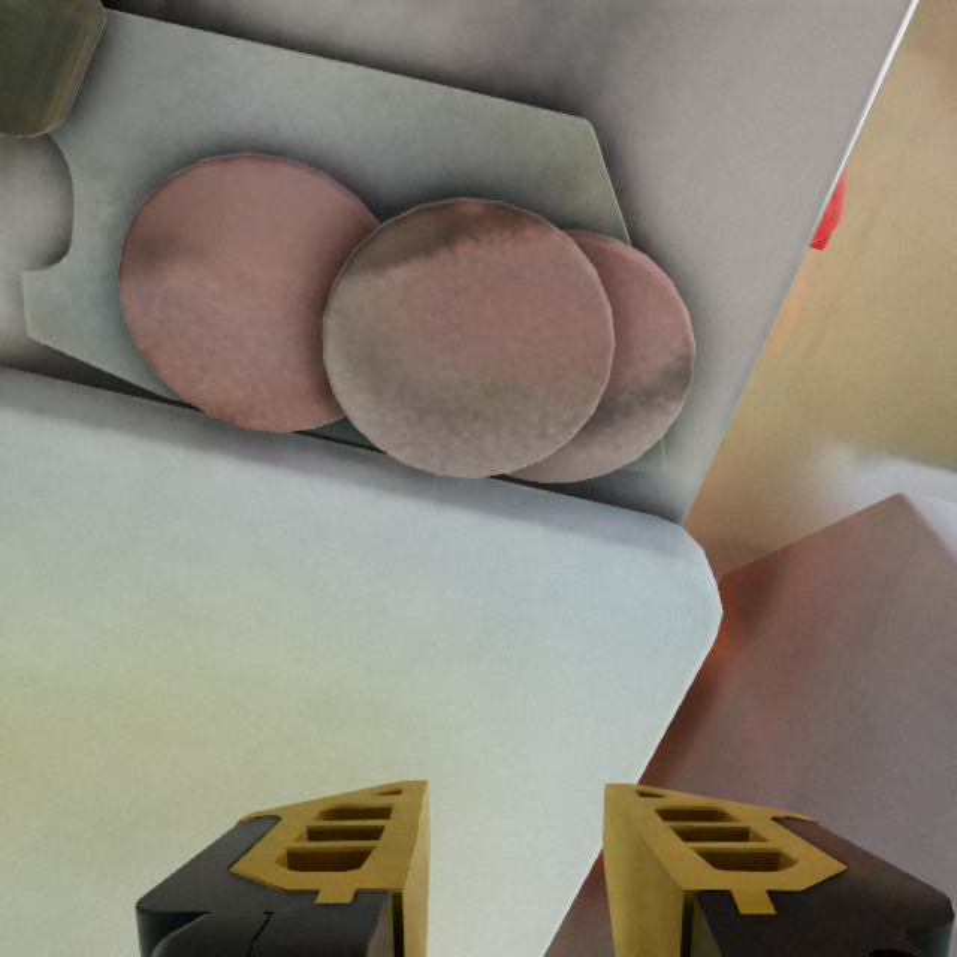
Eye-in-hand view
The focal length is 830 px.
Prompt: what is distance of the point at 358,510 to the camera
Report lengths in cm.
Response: 19.8

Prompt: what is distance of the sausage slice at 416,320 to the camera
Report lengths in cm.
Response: 17.4

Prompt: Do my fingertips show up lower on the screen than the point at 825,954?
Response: no

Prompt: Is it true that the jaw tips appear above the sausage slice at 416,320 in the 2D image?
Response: no

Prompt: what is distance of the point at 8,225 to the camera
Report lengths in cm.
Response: 18.9

